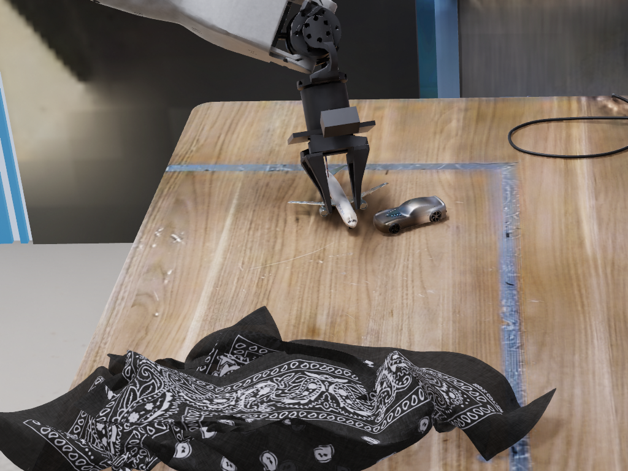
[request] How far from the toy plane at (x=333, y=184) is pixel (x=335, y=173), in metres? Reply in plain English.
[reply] The distance is about 0.04 m.
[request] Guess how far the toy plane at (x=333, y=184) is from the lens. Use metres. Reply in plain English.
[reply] I'd estimate 1.88 m.
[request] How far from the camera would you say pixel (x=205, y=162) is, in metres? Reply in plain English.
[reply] Maybe 2.02 m.
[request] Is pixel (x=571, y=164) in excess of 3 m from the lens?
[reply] No.
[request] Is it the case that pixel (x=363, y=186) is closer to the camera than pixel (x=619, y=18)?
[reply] Yes.
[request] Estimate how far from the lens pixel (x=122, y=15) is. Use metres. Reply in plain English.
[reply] I'd estimate 3.35 m.
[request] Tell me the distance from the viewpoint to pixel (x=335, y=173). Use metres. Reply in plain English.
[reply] It's roughly 1.92 m from the lens.
